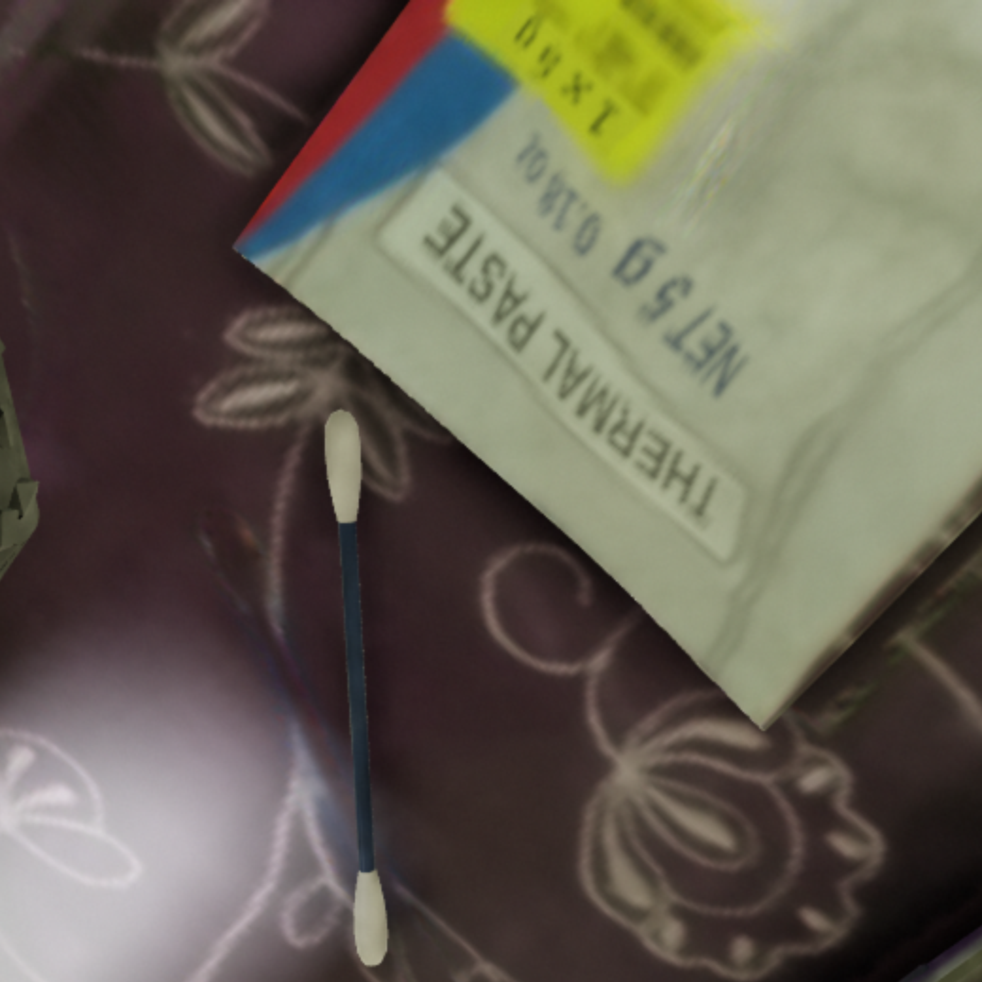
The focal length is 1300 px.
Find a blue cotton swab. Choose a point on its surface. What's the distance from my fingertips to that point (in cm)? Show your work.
Where the fingertips would meet: pixel (601, 382), depth ~ 9.1 cm
Blue cotton swab: pixel (342, 476), depth ~ 17.1 cm
Ahead = object depth - fingertip depth = 17.1 - 9.1 = 8.0 cm
Right of the fingertips ~ -3.2 cm
Down from the fingertips ~ 0.2 cm
Total distance = sqrt(ahead**2 + right**2 + down**2) = sqrt(8.0**2 + (-3.2)**2 + 0.2**2) = 8.6 cm
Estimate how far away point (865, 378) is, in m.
0.15
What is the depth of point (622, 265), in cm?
15.4
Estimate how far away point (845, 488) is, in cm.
15.8
